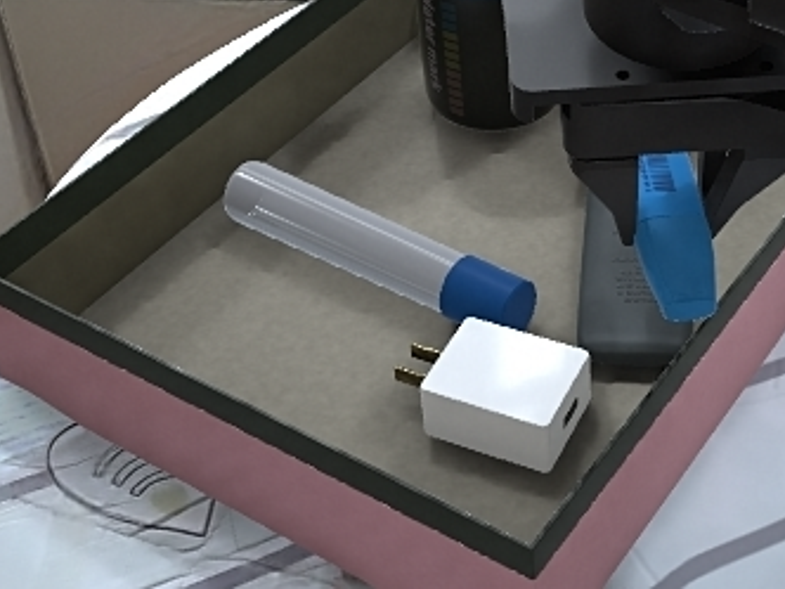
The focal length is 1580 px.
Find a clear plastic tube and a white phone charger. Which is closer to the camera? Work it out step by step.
Clear plastic tube: at (292, 209), depth ≈ 62.3 cm
White phone charger: at (530, 400), depth ≈ 53.3 cm
Depths: 53.3 < 62.3
Closer to the camera: white phone charger
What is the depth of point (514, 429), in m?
0.530
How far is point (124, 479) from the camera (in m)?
0.549
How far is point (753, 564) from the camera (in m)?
0.511
